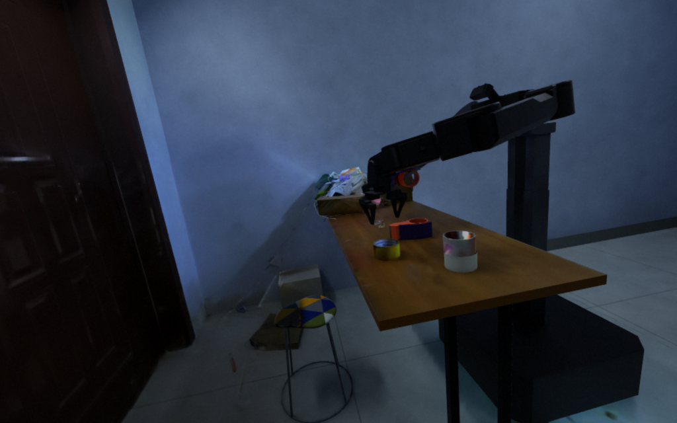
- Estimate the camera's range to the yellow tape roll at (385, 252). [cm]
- It's 88.1 cm away.
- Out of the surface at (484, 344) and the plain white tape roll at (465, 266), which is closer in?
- The plain white tape roll at (465, 266), I think.
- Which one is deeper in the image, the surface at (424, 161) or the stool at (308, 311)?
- The stool at (308, 311), it's more distant.
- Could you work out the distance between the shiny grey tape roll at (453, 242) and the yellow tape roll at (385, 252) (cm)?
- About 21.4 cm apart.
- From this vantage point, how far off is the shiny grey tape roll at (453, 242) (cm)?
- Maybe 74.3 cm.
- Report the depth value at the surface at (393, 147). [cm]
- The depth is 80.1 cm.
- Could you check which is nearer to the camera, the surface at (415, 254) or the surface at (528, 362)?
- It's the surface at (415, 254).
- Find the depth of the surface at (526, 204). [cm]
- It's 115.3 cm away.
